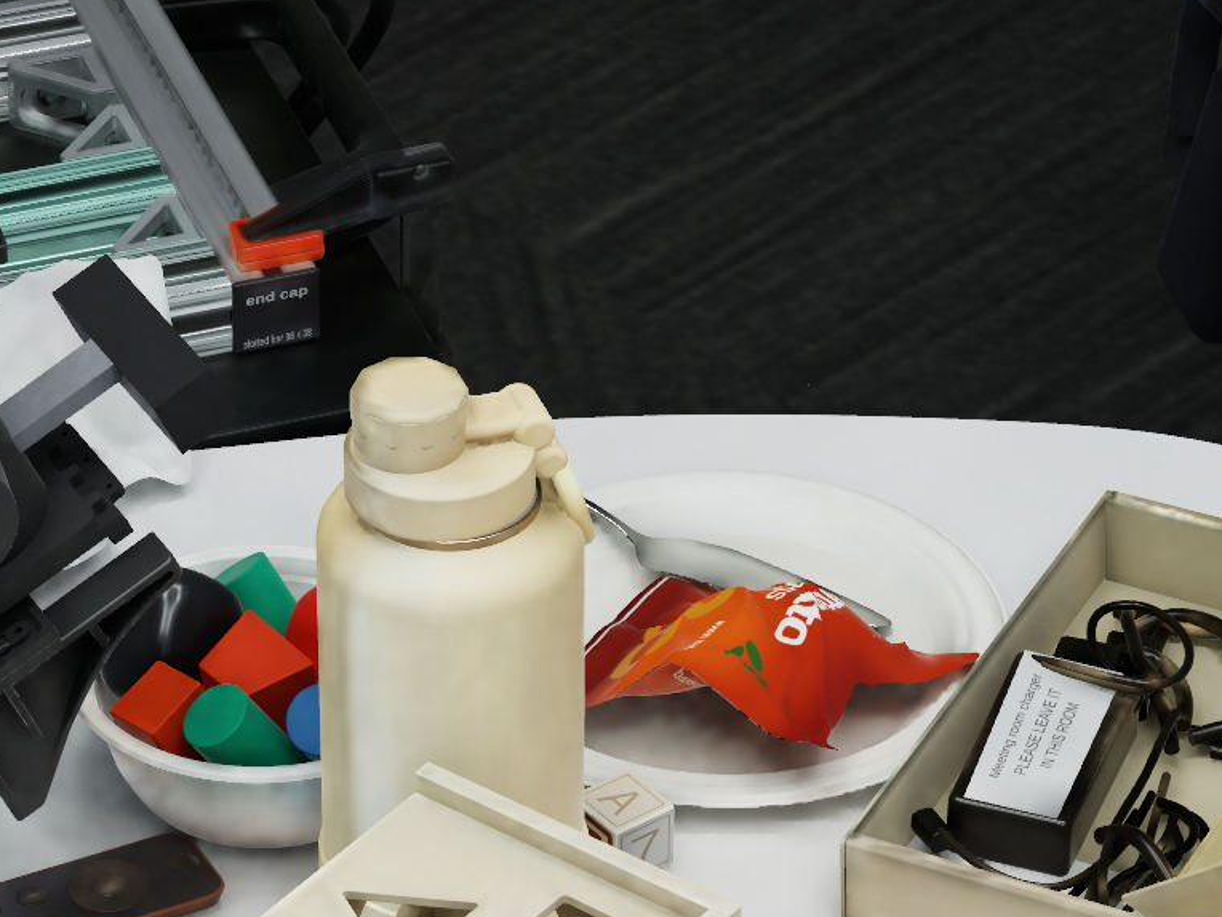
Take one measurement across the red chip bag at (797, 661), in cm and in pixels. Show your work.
Actual span: about 13.0 cm
Opposite edges: (600, 629), (918, 682)
Span in pixels = sqrt((918 - 600)^2 + (682 - 629)^2) = 322 px
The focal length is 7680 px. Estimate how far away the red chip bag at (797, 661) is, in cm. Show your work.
Depth = focal length * actual span / span in pixels = 7680 * 13.0 / 322 = 310.1 cm
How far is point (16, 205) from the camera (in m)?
3.263
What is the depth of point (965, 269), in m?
4.675
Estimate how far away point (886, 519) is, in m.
3.094
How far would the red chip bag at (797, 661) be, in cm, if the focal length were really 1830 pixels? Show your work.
Depth = focal length * actual span / span in pixels = 1830 * 13.0 / 322 = 73.9 cm
